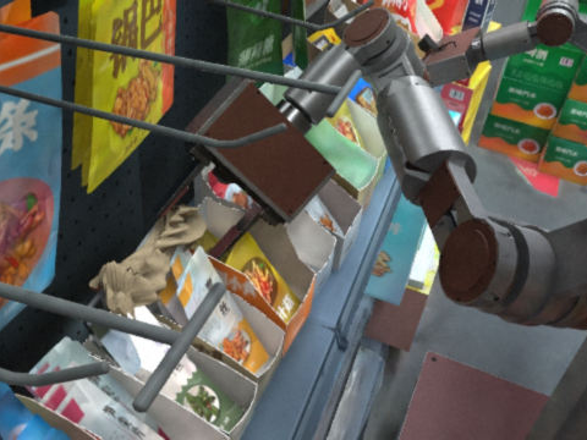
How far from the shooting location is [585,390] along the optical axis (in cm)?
89.6

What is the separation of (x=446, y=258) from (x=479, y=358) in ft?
4.720

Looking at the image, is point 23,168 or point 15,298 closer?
point 15,298

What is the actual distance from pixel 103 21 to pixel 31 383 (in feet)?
1.135

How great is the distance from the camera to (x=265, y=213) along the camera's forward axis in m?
0.713

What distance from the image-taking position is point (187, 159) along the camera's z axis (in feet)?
2.998

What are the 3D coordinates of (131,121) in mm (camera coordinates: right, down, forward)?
(-86, -53, 342)

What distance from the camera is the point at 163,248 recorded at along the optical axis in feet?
2.198

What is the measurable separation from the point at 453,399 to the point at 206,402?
2.802 ft

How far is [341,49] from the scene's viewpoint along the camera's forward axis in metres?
0.689

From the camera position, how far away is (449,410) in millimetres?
1348

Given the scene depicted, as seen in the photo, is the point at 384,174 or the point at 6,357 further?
the point at 384,174

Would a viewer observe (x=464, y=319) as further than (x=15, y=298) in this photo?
Yes

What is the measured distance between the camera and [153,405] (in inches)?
24.74

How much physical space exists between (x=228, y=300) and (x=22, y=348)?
212 mm

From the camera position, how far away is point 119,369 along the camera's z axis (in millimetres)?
612

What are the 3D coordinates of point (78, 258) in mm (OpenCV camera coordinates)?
(-227, 41, 681)

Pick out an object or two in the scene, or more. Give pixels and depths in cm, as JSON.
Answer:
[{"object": "beige crumpled cloth", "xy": [142, 273], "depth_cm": 62.5}]
